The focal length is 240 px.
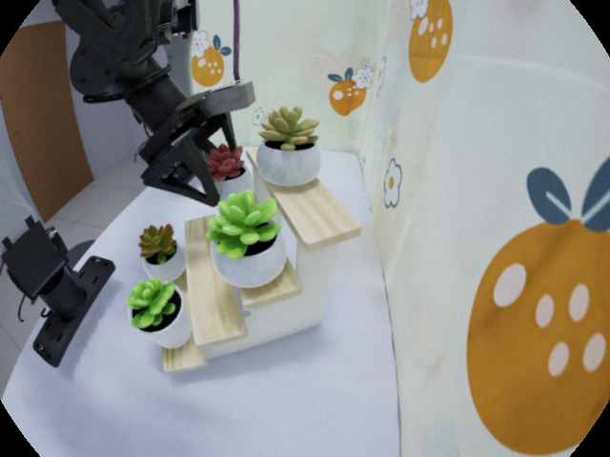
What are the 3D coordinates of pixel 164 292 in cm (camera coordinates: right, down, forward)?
(-13.5, 6.2, 19.9)

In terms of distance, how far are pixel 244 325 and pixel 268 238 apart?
0.098 m

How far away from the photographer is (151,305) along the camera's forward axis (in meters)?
0.190

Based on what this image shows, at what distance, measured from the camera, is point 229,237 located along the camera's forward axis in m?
0.179

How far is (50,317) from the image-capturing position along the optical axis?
0.196 m

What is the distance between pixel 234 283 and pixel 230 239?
0.112 ft

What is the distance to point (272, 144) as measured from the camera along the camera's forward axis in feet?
0.718

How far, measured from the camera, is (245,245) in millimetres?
173

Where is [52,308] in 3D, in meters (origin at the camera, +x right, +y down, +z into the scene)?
(-0.339, 0.108, 0.182)

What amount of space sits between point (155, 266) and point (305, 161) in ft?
0.745

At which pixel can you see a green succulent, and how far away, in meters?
(236,254), 0.160 meters

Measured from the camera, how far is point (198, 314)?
0.701ft

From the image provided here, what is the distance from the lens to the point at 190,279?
0.808 ft

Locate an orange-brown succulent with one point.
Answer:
(155, 245)

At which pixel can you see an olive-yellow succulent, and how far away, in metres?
(286,165), 0.201 metres

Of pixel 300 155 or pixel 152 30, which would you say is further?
pixel 300 155

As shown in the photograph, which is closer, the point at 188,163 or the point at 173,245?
the point at 188,163

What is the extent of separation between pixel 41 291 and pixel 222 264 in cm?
28.0

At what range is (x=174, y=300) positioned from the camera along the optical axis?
21.4cm
